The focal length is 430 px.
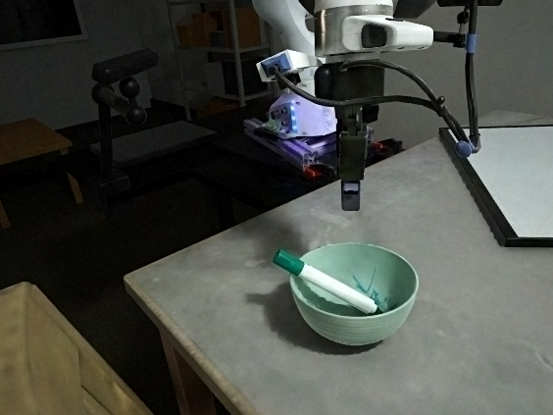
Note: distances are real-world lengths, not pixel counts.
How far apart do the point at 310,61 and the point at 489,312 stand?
0.381 m

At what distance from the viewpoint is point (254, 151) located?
3.975 feet

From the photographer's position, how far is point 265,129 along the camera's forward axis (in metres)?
1.198

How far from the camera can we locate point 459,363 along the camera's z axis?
477mm

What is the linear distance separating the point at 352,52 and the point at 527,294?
389 mm

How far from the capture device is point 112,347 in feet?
5.271

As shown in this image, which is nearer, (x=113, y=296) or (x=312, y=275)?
(x=312, y=275)

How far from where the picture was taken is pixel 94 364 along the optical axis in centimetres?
50.1

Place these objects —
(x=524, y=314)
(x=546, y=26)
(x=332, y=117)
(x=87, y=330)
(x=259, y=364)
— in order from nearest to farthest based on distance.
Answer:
1. (x=259, y=364)
2. (x=524, y=314)
3. (x=332, y=117)
4. (x=87, y=330)
5. (x=546, y=26)

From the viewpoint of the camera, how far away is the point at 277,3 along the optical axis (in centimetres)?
96.6

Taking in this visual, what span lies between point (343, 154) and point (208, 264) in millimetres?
324

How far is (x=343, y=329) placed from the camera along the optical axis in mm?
458

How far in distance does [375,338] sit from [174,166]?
86.5 centimetres

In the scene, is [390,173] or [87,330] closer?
[390,173]

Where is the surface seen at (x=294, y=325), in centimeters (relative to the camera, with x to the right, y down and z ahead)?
(2.3, 15.1, 55.1)

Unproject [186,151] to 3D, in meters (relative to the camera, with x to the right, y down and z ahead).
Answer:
(-0.274, -0.171, 1.303)

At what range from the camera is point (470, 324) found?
529mm
